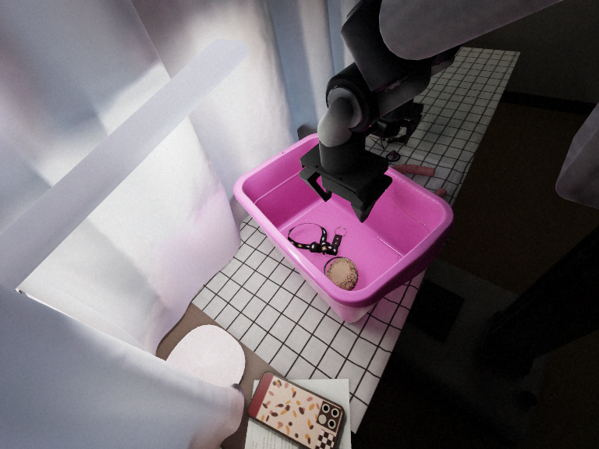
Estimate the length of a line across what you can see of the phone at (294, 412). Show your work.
Real size ≈ 15.5 cm
Edges: (253, 393), (339, 434)
Size in the image = √((339 − 253)² + (434 − 393)²) = 95 px
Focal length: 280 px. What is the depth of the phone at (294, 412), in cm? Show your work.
Depth = focal length × real size ÷ size in the image = 280 × 15.5 ÷ 95 = 45.7 cm
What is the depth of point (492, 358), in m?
0.892
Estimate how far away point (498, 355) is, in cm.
87.1
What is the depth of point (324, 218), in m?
0.719
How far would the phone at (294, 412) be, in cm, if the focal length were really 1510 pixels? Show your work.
Depth = focal length × real size ÷ size in the image = 1510 × 15.5 ÷ 95 = 246.4 cm
